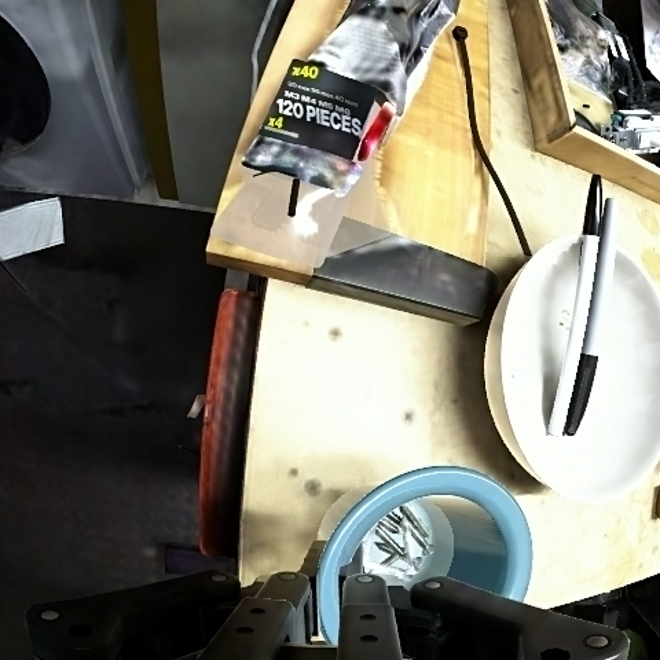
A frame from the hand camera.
The along-axis distance from the fingertips to the long red bar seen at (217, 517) works out to 6 cm.
The along-axis distance from the fingertips to the light switch works out to 9 cm.
The gripper is lined up with the light switch once it moves 23 cm right and 25 cm up.
The left/right displacement of the long red bar relative to the tool tip is 7 cm left.
